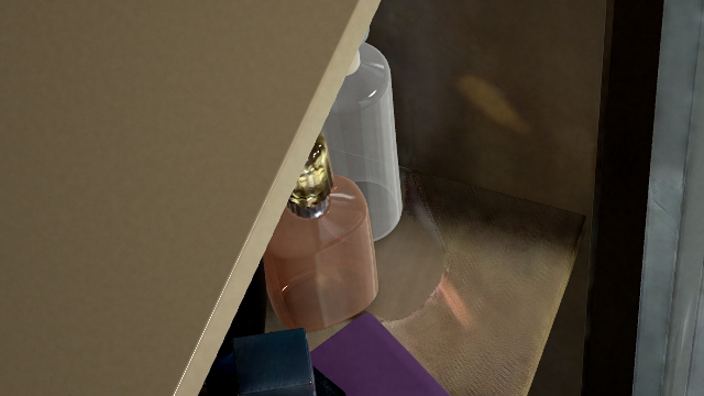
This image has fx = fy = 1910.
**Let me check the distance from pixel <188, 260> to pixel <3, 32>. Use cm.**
approx. 8.9 centimetres

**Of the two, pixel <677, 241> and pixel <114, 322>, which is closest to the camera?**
pixel <114, 322>

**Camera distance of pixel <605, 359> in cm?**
approx. 222.5 centimetres

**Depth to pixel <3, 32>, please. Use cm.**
approx. 49.6 centimetres

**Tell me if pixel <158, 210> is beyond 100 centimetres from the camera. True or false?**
false

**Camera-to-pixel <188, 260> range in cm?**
approx. 45.3 centimetres

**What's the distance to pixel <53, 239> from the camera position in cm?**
approx. 46.0 centimetres

